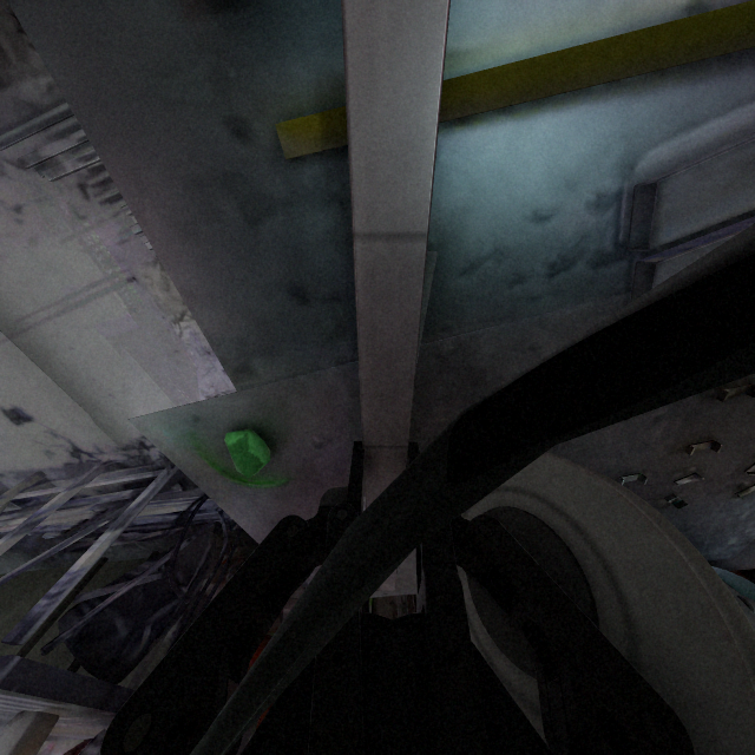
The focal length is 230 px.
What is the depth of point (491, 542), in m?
0.086
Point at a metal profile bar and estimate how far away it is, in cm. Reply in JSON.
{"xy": [381, 119], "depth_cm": 6.3}
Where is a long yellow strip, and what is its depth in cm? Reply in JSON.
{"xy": [553, 71], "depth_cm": 7.5}
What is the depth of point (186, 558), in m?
1.335
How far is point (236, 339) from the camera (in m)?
0.128
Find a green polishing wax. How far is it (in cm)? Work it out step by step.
Pixel: (242, 447)
Opposite edges: (241, 430), (257, 471)
Size in pixels = √((257 − 241)² + (471 − 430)²) = 44 px
Real size ≈ 3.2 cm
Distance = focal length × real size / size in pixels = 230 × 3.2 / 44 = 16.7 cm
